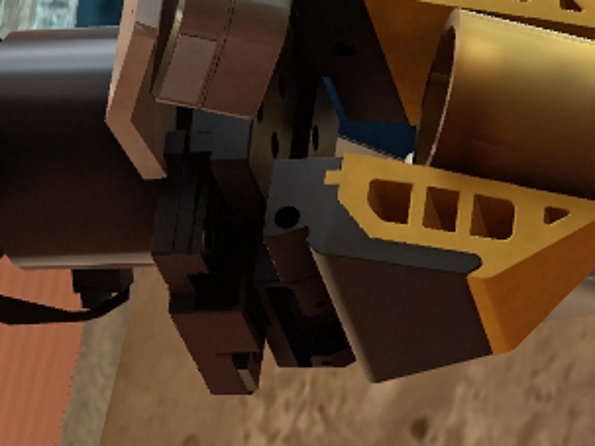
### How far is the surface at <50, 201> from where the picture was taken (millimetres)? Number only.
858

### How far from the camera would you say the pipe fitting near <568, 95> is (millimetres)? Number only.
831

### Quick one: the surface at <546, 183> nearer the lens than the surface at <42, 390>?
Yes.

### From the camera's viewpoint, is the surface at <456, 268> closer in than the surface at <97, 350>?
Yes.

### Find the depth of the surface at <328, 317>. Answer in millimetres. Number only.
867

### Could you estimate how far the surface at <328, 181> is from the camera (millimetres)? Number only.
826

